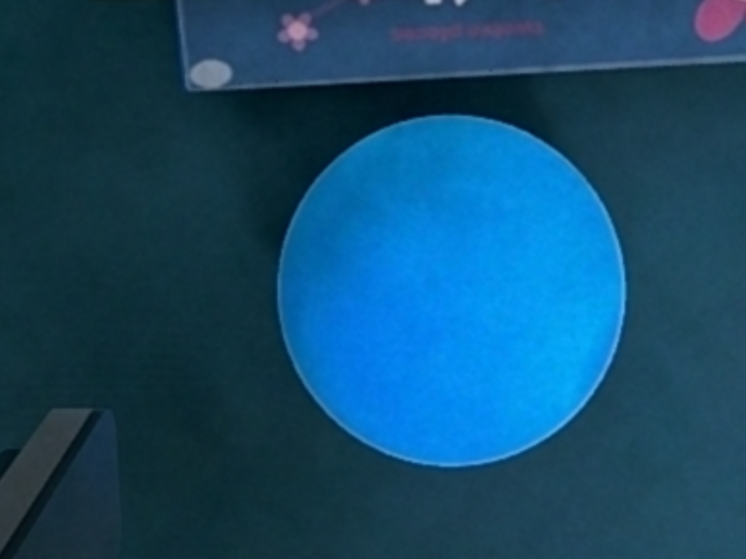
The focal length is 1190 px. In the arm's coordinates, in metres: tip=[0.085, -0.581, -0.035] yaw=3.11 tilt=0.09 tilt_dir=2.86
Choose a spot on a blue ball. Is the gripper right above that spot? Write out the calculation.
Blue ball: pixel (511, 261)
Spot straight below the gripper: (431, 358)
Error right in the picture ≈ 0.014 m
Error up in the picture ≈ 0.014 m
Picture right, in the arm's axes = (cos(yaw), sin(yaw)) = (cos(3.11), sin(3.11)) = (-1.000, 0.032)
Picture up, in the arm's axes = (-sin(yaw), cos(yaw)) = (-0.032, -1.000)
Move = error right · picture right + error up · picture up = 0.014 · (-1.000, 0.032) + 0.014 · (-0.032, -1.000) = (-0.014, -0.014) m
New position = tip + move = (0.085, -0.581) + (-0.014, -0.014) = (0.071, -0.595) m
Distance to move = √((-0.014)² + (-0.014)²) = 0.01980 m
Lined up (within 0.02 m)? 0.01980 < 0.02, so yes
